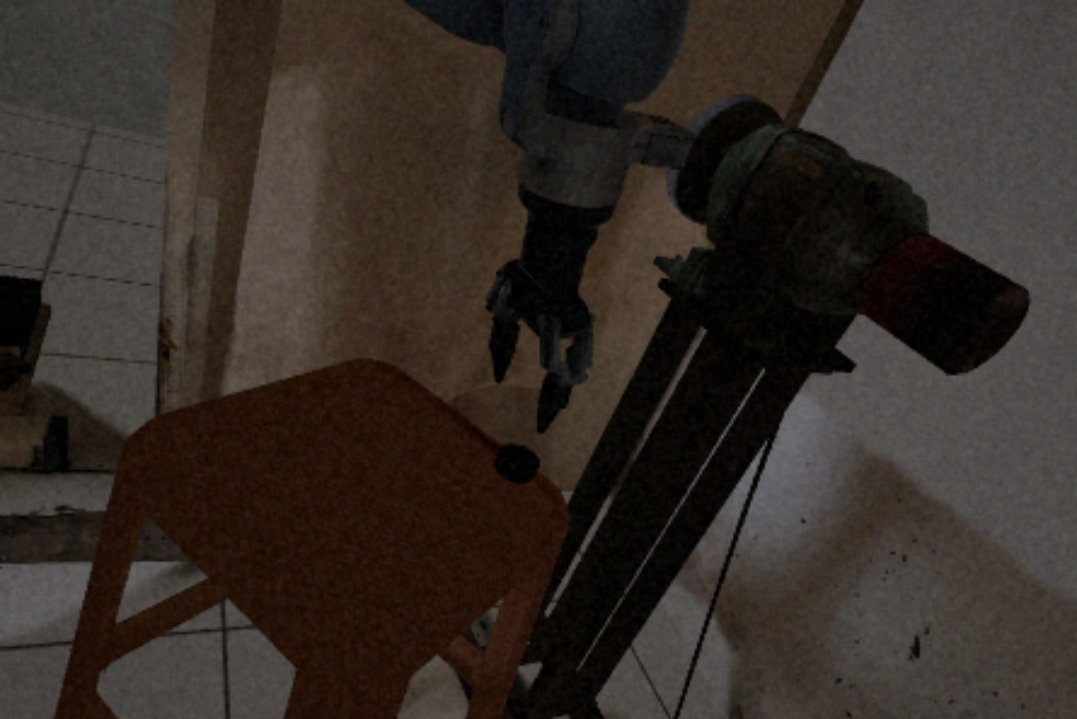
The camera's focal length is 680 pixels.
### The dark red cylinder — depth (cm)? Leave out the unit.
52.0

### What is the longest measurement of the dark red cylinder (cm)? Leave out the unit.
11.3

### Say the depth of the bench grinder. (Unit: cm) Leave out the unit.
60.5

